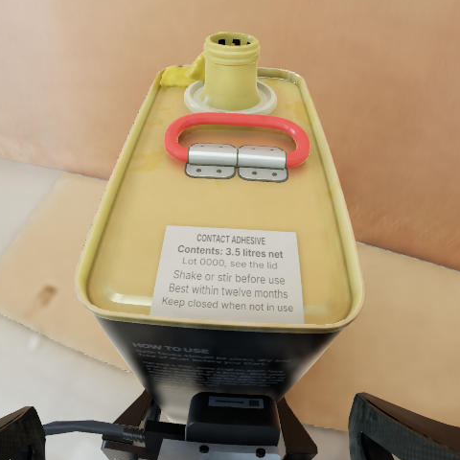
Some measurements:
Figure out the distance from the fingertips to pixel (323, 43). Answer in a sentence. The gap between the jaw tips and pixel (323, 43) is about 0.304 metres.
